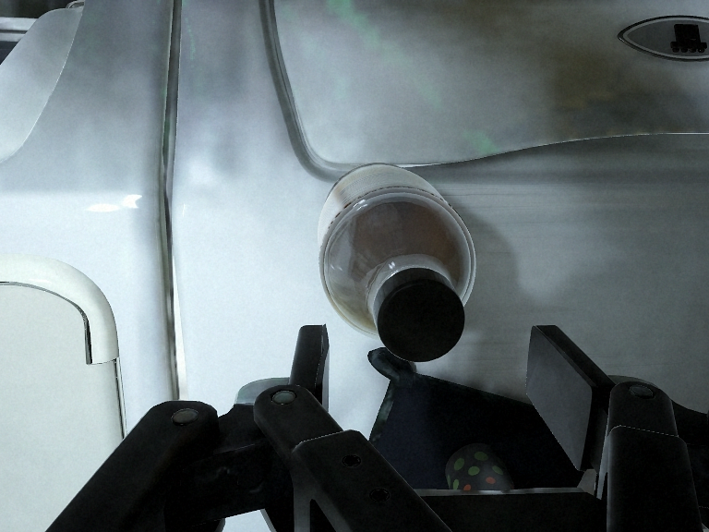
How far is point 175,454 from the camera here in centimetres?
10.2

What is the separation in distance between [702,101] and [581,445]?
349 mm

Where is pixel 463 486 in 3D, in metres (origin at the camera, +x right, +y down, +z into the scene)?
(0.069, 0.137, 0.370)

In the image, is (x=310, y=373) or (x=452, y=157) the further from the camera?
(x=452, y=157)

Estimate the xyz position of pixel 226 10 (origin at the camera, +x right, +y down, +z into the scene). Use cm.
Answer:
(-8.4, -16.8, 39.4)

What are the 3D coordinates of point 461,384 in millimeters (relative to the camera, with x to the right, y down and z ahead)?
(74, 82, 412)

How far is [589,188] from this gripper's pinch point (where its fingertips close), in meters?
0.253

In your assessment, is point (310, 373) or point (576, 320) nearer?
point (310, 373)

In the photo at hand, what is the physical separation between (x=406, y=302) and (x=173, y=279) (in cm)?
24.1

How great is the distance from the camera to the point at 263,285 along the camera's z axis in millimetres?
379

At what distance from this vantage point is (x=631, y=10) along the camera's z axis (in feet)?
1.335

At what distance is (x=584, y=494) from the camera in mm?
97

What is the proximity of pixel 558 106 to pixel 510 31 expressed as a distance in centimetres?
6.2

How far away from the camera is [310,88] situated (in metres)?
0.385

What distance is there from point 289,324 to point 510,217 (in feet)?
0.517

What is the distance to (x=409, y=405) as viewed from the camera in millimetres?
395

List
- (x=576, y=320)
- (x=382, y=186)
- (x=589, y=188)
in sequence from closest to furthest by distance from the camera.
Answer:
(x=382, y=186) → (x=589, y=188) → (x=576, y=320)

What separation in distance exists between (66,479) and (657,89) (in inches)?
18.50

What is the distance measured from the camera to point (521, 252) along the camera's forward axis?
38.0 centimetres

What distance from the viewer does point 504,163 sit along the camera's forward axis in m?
0.392

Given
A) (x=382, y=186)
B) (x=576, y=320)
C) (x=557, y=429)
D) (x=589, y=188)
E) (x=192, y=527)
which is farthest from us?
(x=576, y=320)

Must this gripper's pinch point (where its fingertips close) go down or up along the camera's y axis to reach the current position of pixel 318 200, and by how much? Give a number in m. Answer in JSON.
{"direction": "up", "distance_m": 0.064}

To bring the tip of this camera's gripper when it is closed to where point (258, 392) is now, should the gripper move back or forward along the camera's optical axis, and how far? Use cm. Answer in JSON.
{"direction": "back", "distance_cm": 4.0}

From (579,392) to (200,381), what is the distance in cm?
30.4

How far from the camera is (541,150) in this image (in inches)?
15.72

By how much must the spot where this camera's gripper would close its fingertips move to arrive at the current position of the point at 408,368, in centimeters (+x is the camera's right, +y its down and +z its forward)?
(1.5, 4.4, 22.0)

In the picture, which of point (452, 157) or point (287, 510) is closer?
point (287, 510)
